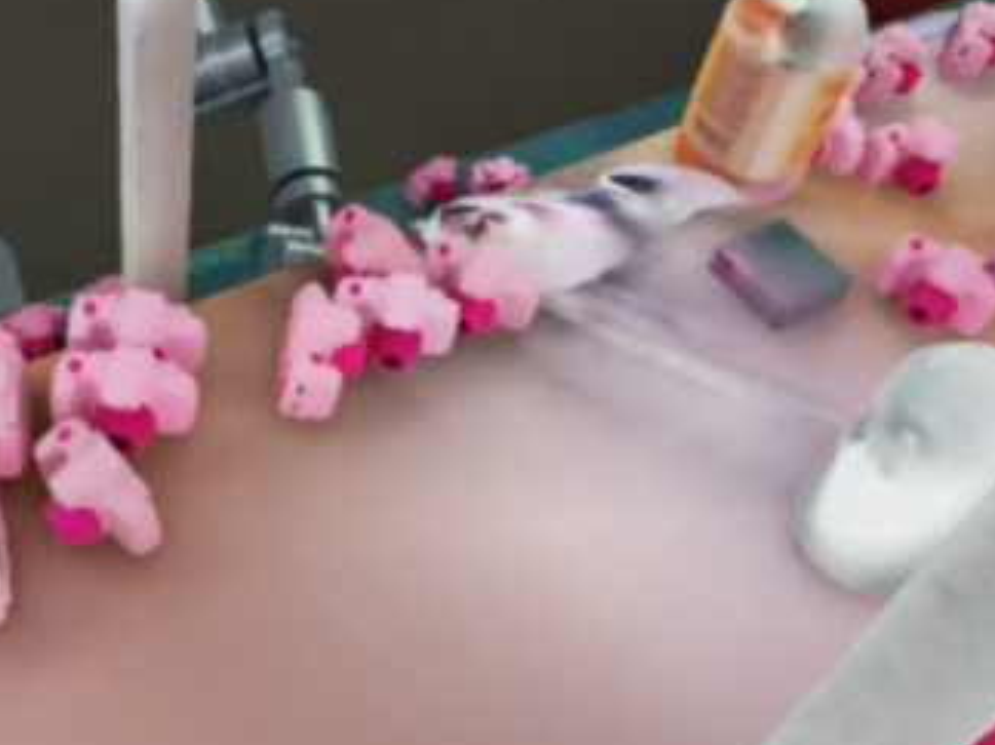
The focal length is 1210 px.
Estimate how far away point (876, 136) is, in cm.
94.6
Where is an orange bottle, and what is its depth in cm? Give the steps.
Location: (787, 109)
Endpoints: (708, 50), (834, 113)
Size in pixels = √((834 - 708)² + (113 - 50)²) = 141 px
Actual size ≈ 10.1 cm
Distance = focal length · actual size / size in pixels = 1210 · 10.1 / 141 = 86.7 cm
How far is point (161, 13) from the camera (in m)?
0.620
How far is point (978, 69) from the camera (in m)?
1.073
